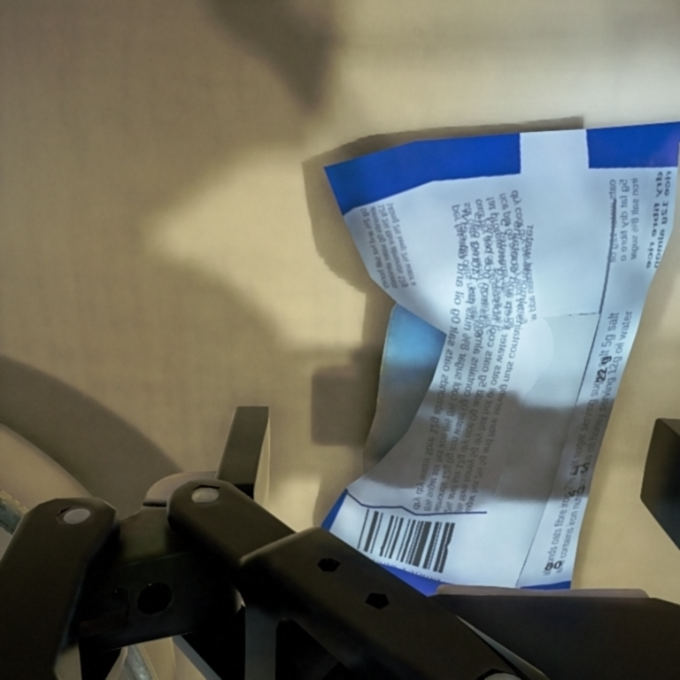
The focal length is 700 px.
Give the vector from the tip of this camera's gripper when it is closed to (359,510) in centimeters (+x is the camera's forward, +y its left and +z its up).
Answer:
(0.1, 2.2, -2.1)

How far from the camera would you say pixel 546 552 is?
0.178 meters

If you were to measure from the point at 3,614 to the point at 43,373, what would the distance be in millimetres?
99

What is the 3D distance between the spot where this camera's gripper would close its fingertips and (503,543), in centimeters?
3.3

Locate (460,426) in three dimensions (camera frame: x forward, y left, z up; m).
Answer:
(0.154, -0.027, -0.019)

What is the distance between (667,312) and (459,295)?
6.7cm

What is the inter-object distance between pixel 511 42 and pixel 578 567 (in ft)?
0.458

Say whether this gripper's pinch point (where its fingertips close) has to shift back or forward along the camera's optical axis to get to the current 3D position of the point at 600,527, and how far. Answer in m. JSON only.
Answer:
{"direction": "forward", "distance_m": 0.021}

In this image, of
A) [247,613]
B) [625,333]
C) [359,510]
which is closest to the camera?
[247,613]

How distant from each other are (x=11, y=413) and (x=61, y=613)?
106 millimetres

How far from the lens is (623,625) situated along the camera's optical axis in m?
0.091

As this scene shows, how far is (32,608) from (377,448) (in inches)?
3.99

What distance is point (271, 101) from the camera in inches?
6.14

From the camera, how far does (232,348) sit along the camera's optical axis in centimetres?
17.4

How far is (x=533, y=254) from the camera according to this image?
0.456ft

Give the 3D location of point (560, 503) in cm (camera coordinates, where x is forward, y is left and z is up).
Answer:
(17.1, -5.4, -4.0)

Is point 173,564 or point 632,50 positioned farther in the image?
point 632,50

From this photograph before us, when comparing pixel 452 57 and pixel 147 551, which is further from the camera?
pixel 452 57

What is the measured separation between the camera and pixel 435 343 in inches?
6.37

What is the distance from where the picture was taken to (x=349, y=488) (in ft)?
0.570

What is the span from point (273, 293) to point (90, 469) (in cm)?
6.8

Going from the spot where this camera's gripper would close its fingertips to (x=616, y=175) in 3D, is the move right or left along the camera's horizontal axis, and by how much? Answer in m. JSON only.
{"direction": "right", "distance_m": 0.029}

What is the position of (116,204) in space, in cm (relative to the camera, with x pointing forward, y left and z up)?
(16.2, 5.2, 3.1)

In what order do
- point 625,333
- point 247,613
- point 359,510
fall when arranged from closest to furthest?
point 247,613, point 625,333, point 359,510

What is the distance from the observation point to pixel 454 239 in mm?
139

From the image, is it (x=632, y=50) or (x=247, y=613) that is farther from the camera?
(x=632, y=50)

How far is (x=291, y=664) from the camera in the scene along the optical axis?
9.4 cm
